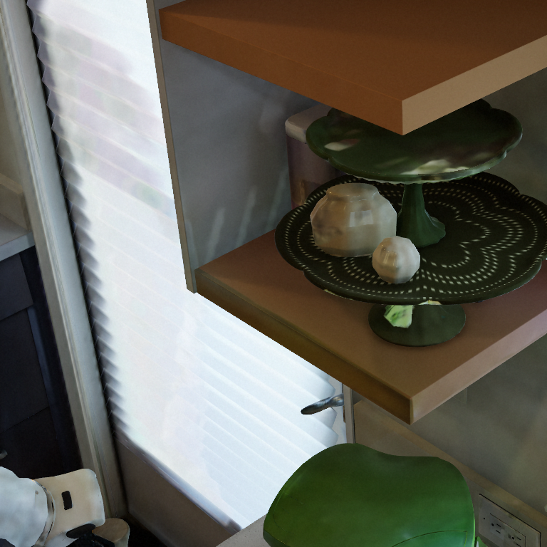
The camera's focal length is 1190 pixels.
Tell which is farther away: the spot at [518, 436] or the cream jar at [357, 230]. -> The spot at [518, 436]
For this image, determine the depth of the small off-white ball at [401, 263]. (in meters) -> About 1.23 meters
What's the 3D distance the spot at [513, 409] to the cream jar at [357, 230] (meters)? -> About 0.51 meters
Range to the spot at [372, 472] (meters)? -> About 1.61 meters
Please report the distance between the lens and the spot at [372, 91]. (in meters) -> About 1.12 meters
